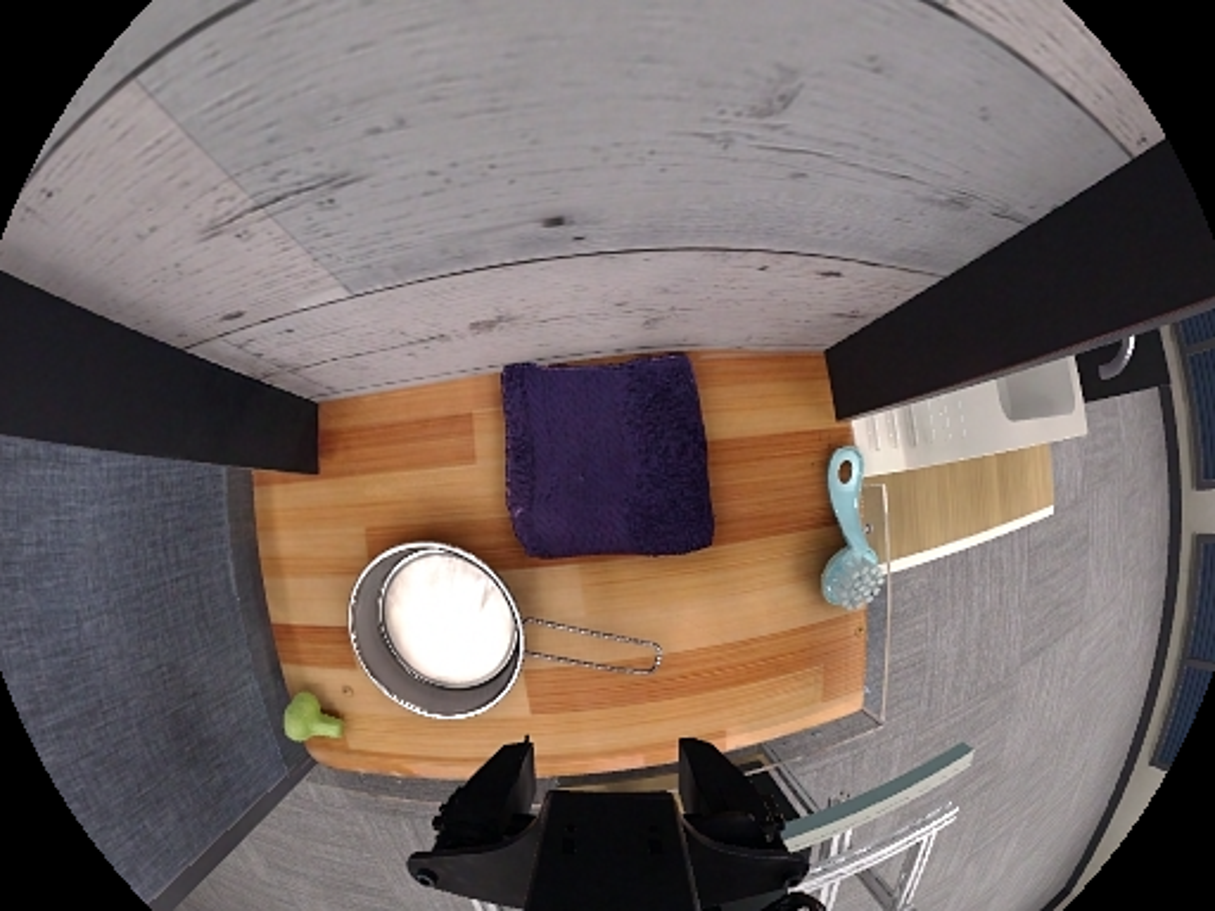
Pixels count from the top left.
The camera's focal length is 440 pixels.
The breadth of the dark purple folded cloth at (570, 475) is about 109 mm.
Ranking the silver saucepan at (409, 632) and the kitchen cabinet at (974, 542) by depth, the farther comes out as the kitchen cabinet.
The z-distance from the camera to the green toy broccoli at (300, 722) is 195 mm.
